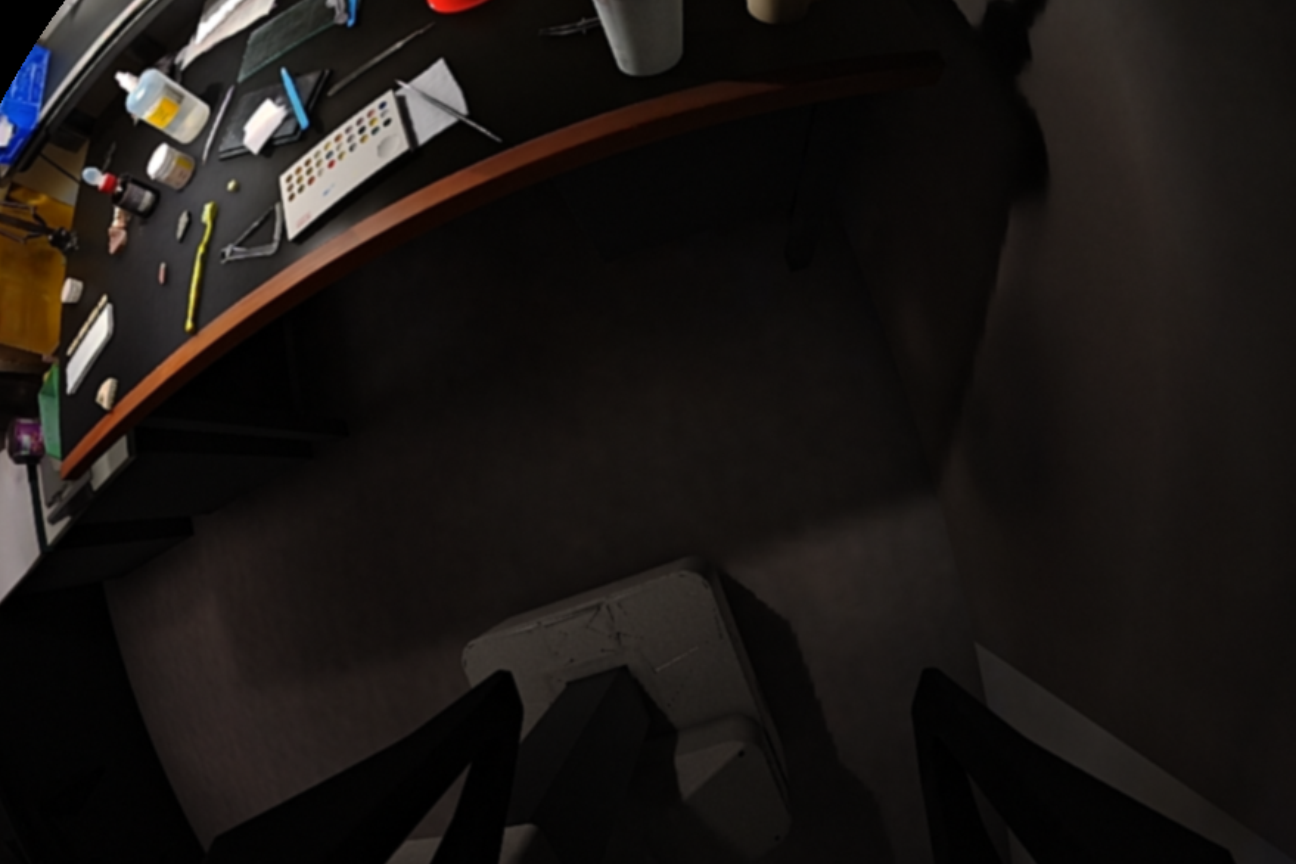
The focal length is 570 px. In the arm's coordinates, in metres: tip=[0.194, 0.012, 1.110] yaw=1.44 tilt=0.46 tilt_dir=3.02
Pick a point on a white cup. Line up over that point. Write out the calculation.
White cup: at (653, 15)
Spot straight below the gripper: (731, 501)
Gap right in the image ≈ -0.055 m
Gap up in the image ≈ 0.393 m
Image right, in the arm's axes = (cos(yaw), sin(yaw)) = (cos(1.44), sin(1.44)) = (0.130, 0.991)
Image up, in the arm's axes = (-sin(yaw), cos(yaw)) = (-0.991, 0.130)
Move = gap right × image right + gap up × image up = -0.055 × (0.130, 0.991) + 0.393 × (-0.991, 0.130) = (-0.397, -0.003) m
Target = tip + move = (0.194, 0.012) + (-0.397, -0.003) = (-0.203, 0.009) m
Length of the move = √((-0.397)² + (-0.003)²) = 0.397 m
Lined up to begin with (within 0.02 m)? 0.397 ≥ 0.02, so no
